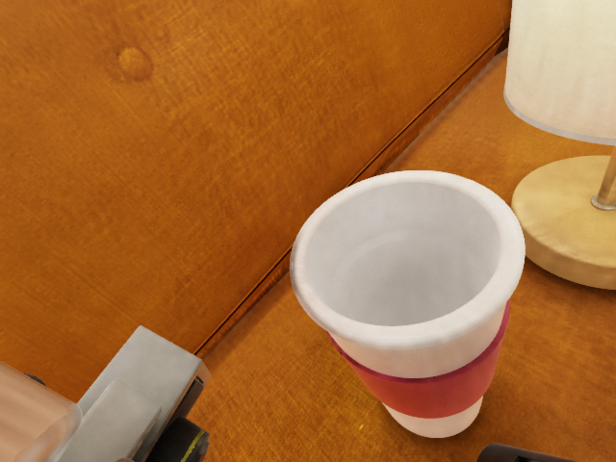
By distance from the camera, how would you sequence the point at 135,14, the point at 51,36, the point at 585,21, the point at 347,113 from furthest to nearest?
1. the point at 347,113
2. the point at 135,14
3. the point at 51,36
4. the point at 585,21

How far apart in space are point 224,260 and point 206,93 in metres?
0.143

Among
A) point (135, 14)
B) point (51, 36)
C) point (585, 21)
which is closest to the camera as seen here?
point (585, 21)

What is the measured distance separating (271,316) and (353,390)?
0.114 meters

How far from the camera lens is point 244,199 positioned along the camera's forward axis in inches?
11.88

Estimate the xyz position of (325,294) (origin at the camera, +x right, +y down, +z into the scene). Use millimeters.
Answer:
(9, 31, 162)

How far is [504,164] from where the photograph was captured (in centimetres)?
35.3

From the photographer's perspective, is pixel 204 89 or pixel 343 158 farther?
pixel 343 158

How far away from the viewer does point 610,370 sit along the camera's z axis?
20.7cm

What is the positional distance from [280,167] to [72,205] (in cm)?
16.7

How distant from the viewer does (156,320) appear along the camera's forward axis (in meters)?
0.285

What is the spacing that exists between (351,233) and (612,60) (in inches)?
5.14

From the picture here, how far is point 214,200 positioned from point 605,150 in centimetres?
37.3

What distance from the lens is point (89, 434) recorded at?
7.5 centimetres

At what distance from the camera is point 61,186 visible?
0.763ft

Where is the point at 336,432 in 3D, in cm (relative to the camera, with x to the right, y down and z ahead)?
(2.0, 14.2, 23.5)

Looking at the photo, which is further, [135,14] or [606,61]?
[135,14]

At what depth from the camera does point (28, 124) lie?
220 mm

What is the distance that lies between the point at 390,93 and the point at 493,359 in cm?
32.7

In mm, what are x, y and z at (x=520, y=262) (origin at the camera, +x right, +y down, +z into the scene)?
(69, 10, 109)

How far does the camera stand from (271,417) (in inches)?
10.16

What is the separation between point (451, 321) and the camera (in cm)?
10.2

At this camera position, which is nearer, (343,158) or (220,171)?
(220,171)
